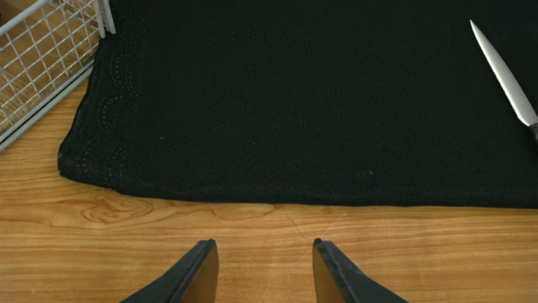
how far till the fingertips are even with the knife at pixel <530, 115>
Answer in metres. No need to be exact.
roughly 0.20 m

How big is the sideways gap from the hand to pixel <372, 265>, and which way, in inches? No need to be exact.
3 in right

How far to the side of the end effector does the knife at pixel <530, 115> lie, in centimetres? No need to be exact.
23 cm right

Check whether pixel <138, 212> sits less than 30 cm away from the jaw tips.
yes

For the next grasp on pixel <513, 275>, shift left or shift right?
right

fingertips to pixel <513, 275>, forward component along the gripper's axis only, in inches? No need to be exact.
roughly 3 in

